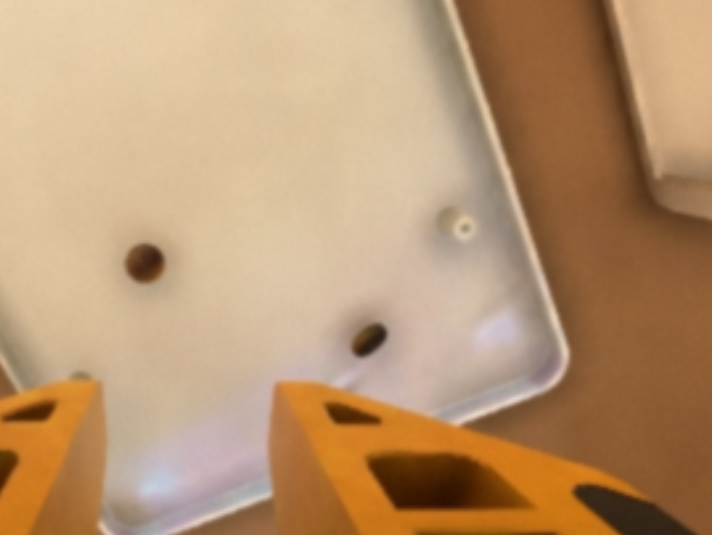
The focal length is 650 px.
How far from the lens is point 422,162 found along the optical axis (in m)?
0.14

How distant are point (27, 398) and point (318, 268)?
8.1 centimetres

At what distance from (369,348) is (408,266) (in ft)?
0.06

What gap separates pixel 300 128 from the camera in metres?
0.13

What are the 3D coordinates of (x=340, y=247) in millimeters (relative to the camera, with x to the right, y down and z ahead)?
(-5, -4, 141)

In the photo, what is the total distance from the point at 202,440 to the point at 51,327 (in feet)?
0.14

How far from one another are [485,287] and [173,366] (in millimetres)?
69

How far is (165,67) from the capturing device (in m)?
0.12

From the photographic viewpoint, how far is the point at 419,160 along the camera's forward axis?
5.51 inches

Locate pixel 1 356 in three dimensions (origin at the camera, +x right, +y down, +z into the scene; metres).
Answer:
(-0.076, 0.019, 0.125)

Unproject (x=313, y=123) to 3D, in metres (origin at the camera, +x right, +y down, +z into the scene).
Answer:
(-0.010, -0.028, 0.133)

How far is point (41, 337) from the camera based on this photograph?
13.1 cm

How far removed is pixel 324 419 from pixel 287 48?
8.4 cm

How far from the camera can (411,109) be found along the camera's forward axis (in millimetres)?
137

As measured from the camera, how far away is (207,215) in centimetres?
13.3

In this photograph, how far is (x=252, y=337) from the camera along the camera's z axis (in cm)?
14.1

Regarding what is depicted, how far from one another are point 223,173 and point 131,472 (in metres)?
0.07

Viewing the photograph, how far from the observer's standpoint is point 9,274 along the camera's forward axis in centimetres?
12.6
